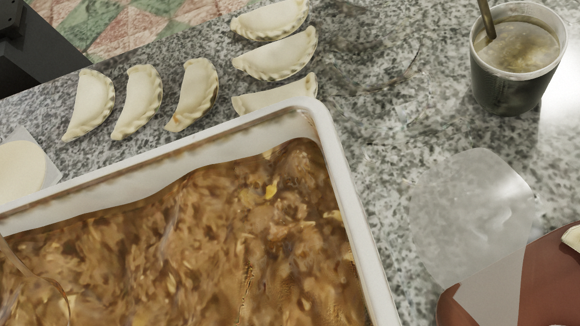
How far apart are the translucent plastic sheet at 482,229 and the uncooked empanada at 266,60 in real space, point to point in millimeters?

281 millimetres

